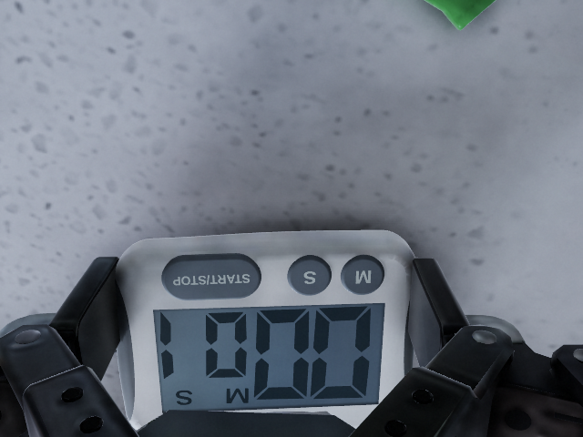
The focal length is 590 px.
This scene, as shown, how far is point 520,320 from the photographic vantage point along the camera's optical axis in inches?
7.63

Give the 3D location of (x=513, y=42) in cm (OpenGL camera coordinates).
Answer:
(6.1, 4.9, -16.2)

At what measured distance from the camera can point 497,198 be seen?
17.8 centimetres

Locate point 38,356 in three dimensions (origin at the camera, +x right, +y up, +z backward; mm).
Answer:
(-49, -27, -115)

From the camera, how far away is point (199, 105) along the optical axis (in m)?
0.167

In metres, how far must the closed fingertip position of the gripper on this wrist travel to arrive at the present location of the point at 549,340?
0.099

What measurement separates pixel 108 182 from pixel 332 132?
0.068 m

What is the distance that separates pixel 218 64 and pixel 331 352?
87mm

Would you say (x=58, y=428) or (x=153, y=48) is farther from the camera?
(x=153, y=48)

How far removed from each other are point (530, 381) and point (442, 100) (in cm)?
8.4

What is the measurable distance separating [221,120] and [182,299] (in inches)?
2.04

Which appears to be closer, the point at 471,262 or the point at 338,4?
the point at 338,4

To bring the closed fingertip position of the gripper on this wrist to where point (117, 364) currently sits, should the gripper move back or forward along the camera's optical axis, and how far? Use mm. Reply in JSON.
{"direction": "forward", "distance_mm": 20}

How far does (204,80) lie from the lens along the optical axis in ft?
0.541

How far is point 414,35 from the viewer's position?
6.34 inches

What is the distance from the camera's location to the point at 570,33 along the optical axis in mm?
161

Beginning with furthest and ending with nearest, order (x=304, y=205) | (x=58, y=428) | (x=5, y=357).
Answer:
(x=304, y=205) → (x=5, y=357) → (x=58, y=428)

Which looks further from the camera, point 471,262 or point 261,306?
point 471,262

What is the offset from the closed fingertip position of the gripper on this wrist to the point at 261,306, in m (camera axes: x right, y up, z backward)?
(-0.001, -0.008, 0.017)

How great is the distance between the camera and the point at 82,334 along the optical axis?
0.133 metres

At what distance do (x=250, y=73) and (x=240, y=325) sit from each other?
0.070 m

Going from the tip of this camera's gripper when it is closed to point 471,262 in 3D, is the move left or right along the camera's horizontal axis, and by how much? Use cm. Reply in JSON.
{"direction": "right", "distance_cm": 6.4}

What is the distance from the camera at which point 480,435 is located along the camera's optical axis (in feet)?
0.368

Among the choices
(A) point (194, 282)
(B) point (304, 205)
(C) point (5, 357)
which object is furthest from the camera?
(B) point (304, 205)

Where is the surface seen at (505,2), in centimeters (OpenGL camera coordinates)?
(5.8, 5.8, -15.8)

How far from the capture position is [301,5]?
15.8cm

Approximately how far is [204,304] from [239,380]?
0.086ft
